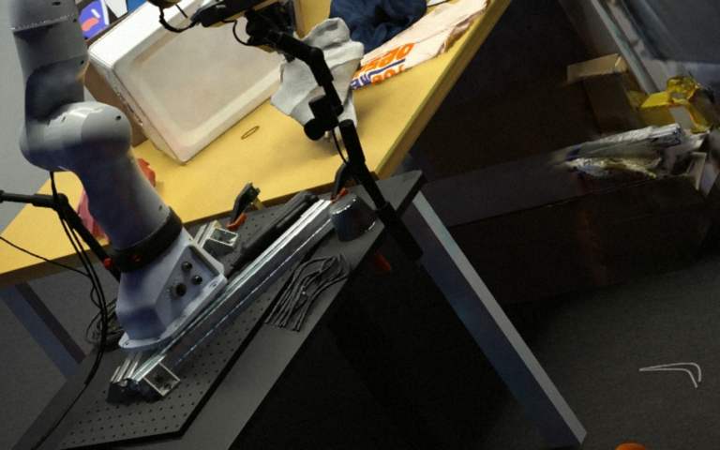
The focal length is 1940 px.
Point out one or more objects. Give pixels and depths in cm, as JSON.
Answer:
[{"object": "metal cup", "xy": [362, 219], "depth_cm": 325.4}]

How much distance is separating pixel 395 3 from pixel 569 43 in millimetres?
538

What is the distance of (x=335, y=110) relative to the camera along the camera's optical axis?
10.290 ft

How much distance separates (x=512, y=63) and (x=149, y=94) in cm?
87.7

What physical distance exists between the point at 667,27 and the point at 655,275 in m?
0.567

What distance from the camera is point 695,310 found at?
155.23 inches

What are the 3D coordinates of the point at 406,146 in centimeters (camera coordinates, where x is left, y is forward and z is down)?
(-8.5, 354.6, -14.3)

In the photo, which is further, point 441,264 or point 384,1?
point 384,1

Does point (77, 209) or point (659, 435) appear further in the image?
point (77, 209)

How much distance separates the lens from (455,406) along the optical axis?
13.717 ft

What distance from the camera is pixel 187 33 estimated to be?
4.009 metres

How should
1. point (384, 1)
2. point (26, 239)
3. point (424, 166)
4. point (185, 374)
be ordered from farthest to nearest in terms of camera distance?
point (424, 166) > point (26, 239) > point (384, 1) > point (185, 374)

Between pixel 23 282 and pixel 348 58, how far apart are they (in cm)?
108.9

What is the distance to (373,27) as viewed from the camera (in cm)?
395.9

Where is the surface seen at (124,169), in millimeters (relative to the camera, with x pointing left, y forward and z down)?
(379, 3128, -90)

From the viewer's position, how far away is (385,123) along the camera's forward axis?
361.8cm

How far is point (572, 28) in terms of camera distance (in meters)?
4.262

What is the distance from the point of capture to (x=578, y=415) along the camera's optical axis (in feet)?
12.713
